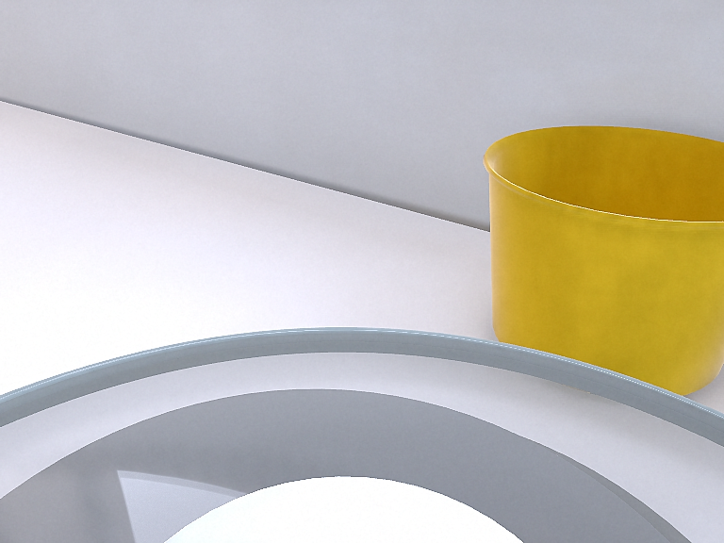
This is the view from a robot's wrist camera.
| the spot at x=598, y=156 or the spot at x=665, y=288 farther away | The spot at x=598, y=156 |
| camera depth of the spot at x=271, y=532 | 0.092 m |
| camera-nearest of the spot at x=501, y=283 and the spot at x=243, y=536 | The spot at x=243, y=536 |
